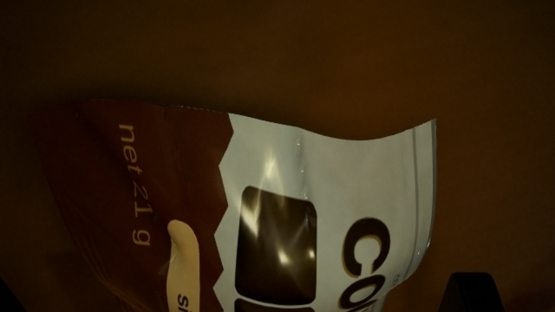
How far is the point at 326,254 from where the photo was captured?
97mm

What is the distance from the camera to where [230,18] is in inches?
3.87

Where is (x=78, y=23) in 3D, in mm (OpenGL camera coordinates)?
(-35, 23, -91)

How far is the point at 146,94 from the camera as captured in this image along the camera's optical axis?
10.5 centimetres

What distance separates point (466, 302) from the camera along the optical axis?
92 millimetres

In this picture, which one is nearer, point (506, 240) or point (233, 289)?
point (233, 289)

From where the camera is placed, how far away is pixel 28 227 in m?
0.121

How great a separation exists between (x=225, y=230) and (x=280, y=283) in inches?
0.56

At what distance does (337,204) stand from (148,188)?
1.44 inches

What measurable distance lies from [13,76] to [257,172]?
48 millimetres

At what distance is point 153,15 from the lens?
94mm

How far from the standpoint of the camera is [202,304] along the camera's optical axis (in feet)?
0.345

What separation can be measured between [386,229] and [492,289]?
22 millimetres

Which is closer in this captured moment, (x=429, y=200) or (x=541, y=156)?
(x=429, y=200)

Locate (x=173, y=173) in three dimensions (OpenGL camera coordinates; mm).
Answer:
(-20, -3, -99)

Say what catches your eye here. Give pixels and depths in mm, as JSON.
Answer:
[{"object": "snack packet", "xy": [130, 196], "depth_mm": 104}]

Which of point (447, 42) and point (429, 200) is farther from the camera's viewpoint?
point (447, 42)

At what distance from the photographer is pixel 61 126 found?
0.319 feet
